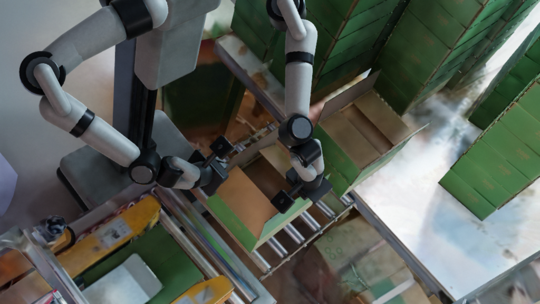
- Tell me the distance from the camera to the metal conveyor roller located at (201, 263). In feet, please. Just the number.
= 5.5
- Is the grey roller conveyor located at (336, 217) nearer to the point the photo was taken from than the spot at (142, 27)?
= no
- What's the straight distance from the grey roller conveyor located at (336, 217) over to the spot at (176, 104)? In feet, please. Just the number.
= 3.9
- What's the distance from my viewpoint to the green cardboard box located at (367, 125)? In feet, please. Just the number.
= 5.9
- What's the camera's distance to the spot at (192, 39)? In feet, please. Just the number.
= 5.4
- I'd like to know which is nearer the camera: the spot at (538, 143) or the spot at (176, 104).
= spot at (538, 143)
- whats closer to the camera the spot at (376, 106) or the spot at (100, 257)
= spot at (100, 257)
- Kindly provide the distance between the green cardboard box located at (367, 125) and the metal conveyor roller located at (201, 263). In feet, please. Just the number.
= 2.1
